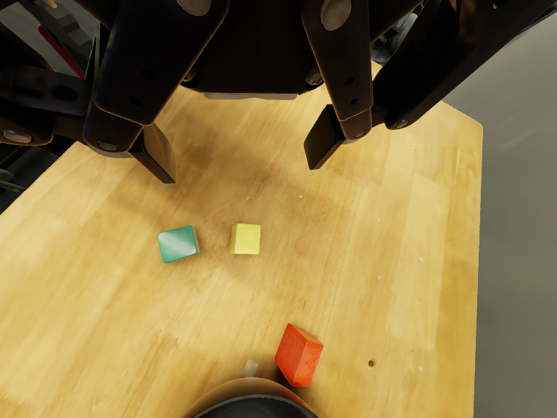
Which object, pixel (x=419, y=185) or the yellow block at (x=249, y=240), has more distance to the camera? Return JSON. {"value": "pixel (x=419, y=185)"}
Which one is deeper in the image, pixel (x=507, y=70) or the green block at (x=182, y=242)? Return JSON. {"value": "pixel (x=507, y=70)"}
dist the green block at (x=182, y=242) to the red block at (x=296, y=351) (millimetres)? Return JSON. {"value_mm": 163}
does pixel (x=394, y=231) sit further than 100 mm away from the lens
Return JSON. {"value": true}
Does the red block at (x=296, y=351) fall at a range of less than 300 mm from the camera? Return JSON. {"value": true}
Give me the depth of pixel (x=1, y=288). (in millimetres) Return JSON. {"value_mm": 170}
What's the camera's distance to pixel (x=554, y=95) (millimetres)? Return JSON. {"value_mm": 372}
